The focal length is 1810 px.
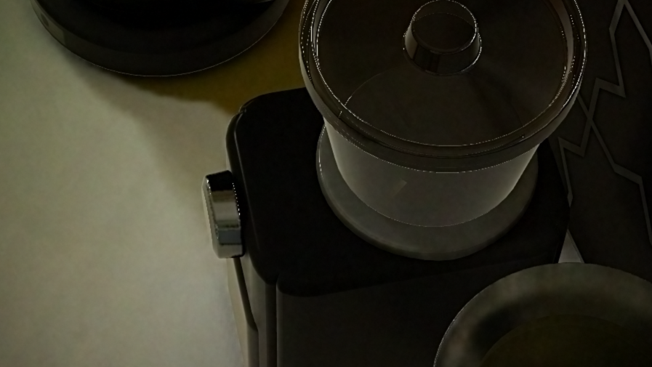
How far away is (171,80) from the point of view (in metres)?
1.077

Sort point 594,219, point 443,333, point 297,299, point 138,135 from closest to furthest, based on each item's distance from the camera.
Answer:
point 297,299, point 443,333, point 594,219, point 138,135

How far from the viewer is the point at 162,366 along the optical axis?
0.981 m

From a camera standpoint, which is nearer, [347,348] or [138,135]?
[347,348]

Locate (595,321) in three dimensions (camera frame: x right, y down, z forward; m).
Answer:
(0.123, 0.063, 0.822)

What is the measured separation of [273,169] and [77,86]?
10.27 inches

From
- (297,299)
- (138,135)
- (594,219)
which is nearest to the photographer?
(297,299)

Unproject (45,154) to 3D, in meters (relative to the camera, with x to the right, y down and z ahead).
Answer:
(-0.163, -0.017, 1.049)

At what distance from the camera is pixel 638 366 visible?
83.5 cm

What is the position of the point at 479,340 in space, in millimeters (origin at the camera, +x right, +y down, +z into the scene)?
(68, 70, 806)

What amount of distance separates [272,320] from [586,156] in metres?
0.209

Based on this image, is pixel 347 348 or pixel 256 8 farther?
pixel 256 8

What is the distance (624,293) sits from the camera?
2.667ft

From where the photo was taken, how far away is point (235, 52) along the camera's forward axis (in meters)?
1.079

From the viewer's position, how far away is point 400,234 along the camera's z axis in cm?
82.7

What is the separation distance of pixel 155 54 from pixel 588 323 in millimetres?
347

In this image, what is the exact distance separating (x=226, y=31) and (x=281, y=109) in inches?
8.01

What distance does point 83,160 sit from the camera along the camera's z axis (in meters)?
1.047

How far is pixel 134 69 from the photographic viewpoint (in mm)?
1069

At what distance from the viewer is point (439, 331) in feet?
2.901

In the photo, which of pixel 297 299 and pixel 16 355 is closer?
pixel 297 299

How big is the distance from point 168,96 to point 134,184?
0.209ft

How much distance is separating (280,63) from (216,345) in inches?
7.50
